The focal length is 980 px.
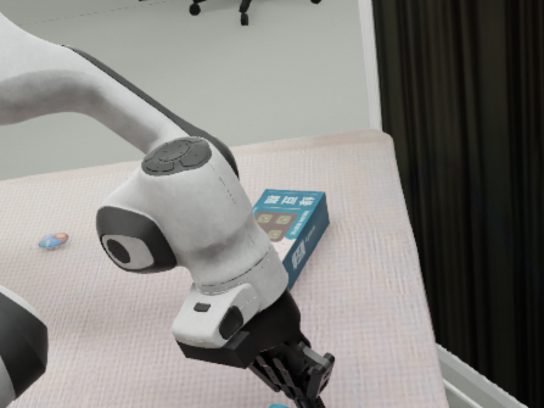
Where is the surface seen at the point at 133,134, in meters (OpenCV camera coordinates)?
(-0.153, -0.076, 1.075)

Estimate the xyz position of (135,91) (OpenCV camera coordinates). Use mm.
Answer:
(-148, -122, 1061)

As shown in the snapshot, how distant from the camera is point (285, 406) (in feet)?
3.563

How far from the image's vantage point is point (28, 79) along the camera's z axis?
989 mm

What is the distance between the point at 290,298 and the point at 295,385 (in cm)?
9.7

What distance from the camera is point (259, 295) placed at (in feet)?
3.175

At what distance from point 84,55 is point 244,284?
31.1cm

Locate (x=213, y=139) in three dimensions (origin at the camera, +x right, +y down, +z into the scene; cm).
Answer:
(-6.3, -7.0, 105.7)

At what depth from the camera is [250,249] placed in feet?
3.142

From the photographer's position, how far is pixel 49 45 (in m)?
1.025

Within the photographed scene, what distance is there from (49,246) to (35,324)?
0.752 m

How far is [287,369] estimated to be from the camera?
1027mm

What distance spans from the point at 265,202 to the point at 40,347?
0.687 metres

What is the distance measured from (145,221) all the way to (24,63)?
20.7cm

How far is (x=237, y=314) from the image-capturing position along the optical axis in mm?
955

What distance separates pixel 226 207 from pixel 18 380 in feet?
0.876

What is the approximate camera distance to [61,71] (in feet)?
3.332

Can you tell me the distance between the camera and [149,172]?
3.043 feet
